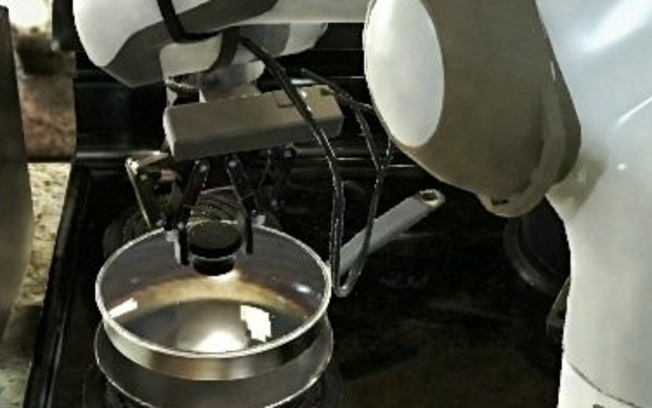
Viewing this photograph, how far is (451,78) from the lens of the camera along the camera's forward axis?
554 millimetres

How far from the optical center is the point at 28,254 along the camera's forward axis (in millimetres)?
1482

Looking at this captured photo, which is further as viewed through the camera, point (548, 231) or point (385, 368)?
point (548, 231)

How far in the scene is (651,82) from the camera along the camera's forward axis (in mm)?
572

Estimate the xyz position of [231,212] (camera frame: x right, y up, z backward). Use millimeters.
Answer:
(-101, -9, -1476)

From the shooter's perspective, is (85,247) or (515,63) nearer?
(515,63)

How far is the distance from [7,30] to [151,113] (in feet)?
0.79

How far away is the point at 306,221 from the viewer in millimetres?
1491

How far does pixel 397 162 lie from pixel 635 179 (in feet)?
3.39

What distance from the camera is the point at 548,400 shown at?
4.114 feet

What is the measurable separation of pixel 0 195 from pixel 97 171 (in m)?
0.23

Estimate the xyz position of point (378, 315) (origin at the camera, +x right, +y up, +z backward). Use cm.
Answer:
(5.2, -10.9, -135.4)

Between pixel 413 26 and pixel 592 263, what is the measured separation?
122 millimetres

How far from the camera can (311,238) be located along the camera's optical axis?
57.62 inches

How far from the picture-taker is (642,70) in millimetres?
569

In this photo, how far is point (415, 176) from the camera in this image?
1.57m

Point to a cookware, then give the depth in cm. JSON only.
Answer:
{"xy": [188, 308], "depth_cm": 114.4}

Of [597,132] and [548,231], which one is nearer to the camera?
[597,132]
